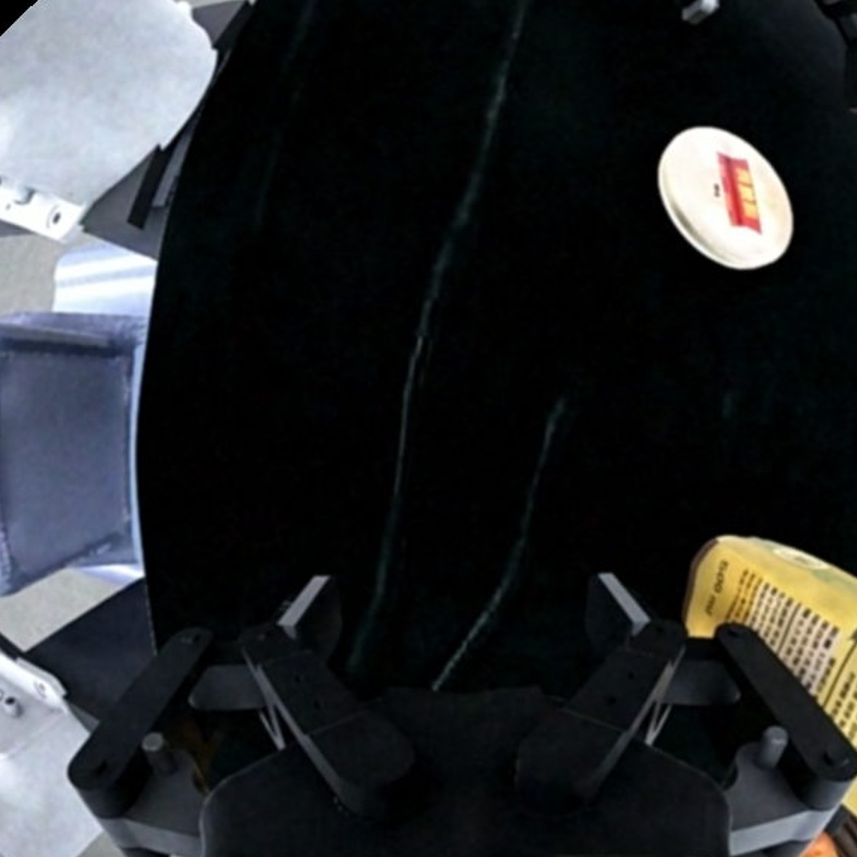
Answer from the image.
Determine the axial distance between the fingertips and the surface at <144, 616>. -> Roughly 19.7 cm ahead of the tips.
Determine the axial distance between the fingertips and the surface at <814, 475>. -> Roughly 5.2 cm ahead of the tips.
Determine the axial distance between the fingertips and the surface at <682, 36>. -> Roughly 5.4 cm ahead of the tips.
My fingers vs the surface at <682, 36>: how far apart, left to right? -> It's 13.6 cm right.
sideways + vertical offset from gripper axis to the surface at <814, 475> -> To center the surface at <814, 475> on the tool axis, the gripper moves 20.0 cm right and 3.4 cm up.
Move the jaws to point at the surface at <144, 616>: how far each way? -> The move is 33.8 cm left and 14.4 cm down.
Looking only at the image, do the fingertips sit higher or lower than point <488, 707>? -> The fingertips are higher in the image.
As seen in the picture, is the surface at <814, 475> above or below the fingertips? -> The surface at <814, 475> appears above the fingertips in the picture.
